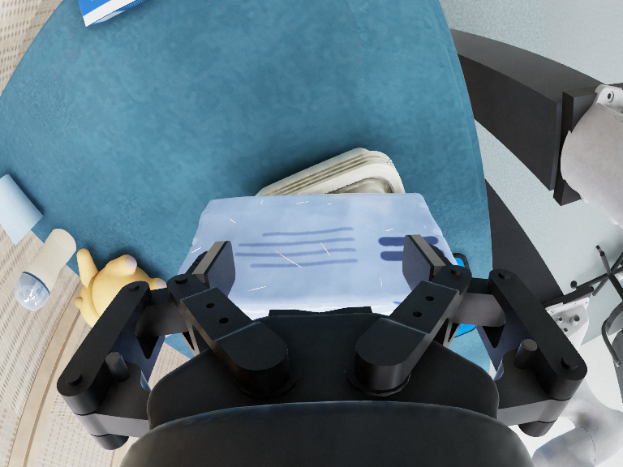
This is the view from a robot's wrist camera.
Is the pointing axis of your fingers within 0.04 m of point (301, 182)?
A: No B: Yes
B
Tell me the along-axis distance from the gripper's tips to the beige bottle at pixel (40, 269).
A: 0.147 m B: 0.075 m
A
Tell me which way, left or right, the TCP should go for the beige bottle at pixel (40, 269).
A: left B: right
A
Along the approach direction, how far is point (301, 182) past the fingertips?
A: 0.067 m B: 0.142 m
B
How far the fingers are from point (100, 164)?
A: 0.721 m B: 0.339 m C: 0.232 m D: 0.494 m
B
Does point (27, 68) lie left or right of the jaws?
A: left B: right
A
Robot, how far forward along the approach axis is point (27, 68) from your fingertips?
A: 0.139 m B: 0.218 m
A
